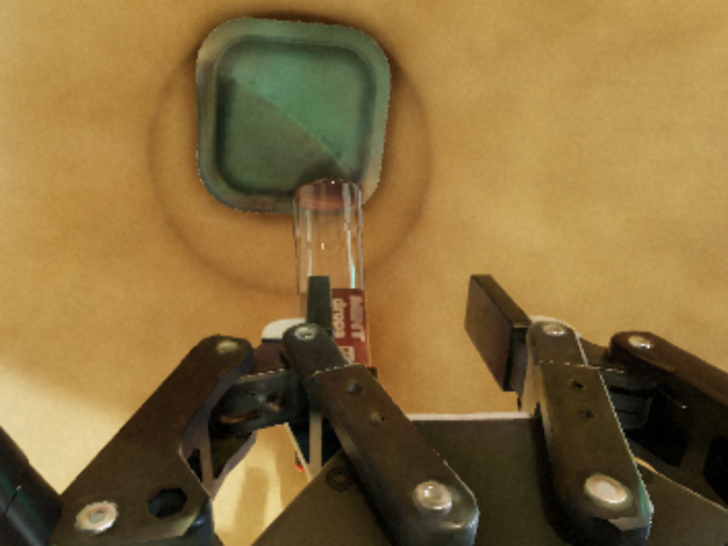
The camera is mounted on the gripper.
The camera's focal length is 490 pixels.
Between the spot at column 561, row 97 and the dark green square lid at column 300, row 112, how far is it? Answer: roughly 11.6 cm
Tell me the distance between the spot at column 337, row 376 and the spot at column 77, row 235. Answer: approx 17.4 cm
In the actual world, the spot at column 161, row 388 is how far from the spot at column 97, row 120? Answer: It's about 16.4 cm.
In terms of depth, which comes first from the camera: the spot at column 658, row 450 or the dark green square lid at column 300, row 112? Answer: It's the spot at column 658, row 450.
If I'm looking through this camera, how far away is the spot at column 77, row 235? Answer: 21.4 cm.
